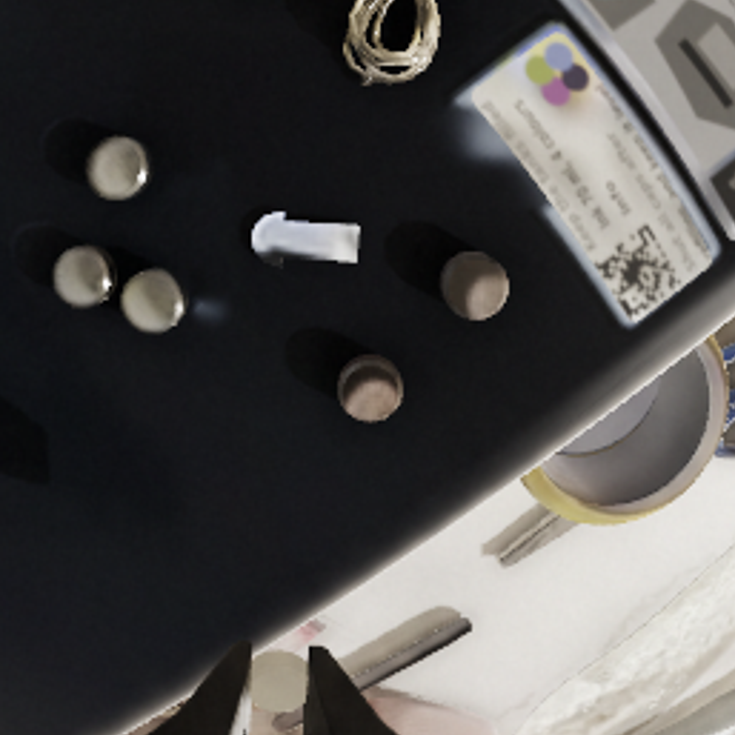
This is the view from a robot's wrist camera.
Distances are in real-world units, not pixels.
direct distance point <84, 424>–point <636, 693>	371 millimetres.
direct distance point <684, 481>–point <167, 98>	222 millimetres.
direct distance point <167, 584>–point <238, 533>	23 millimetres.
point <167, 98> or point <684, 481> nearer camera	Point <167, 98>.
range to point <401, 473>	125 millimetres.
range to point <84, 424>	121 millimetres.
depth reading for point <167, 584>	132 millimetres.
